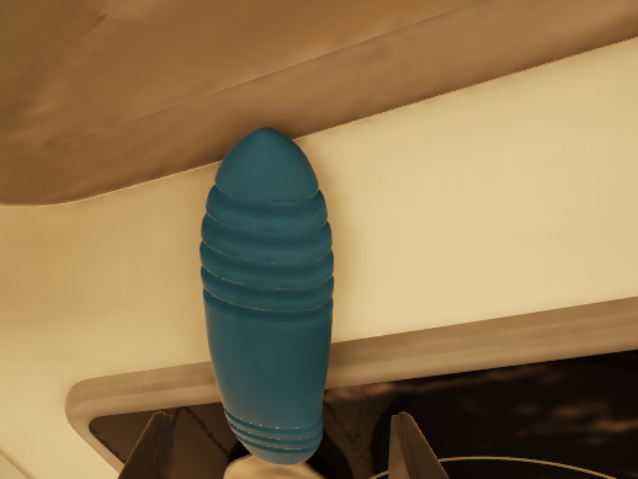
**Question:** By how much should the gripper move forward to bring its tips level with the spoon, in m? Tell me briefly.
**Answer:** Close to 0.005 m.

**Question:** Side offset from my fingertips to the spoon, in m? Tell me briefly.
**Answer:** Looks like 0.003 m left.

**Question:** In the direction the gripper is pointing, how far off is point (426, 186), in m? Tell me briefly.
**Answer:** 0.015 m.

**Question:** is point (426, 186) on the gripper's right side
**Answer:** Yes

**Question:** Advance the TCP 0.04 m along its approach direction: would it remain short of point (360, 280)?
**Answer:** No

**Question:** What direction, left or right, puts the gripper in line with point (360, 280)? Answer in a sentence.
**Answer:** I'd say right.

**Question:** How much should the hand move up or down, in its own frame, to line up with the spoon, in m? Tell me briefly.
**Answer:** Should be 0.037 m up.

**Question:** Tell me the gap between the fingertips and point (246, 282). Report lengths in m. Answer in a sentence.
**Answer:** That's about 0.027 m.

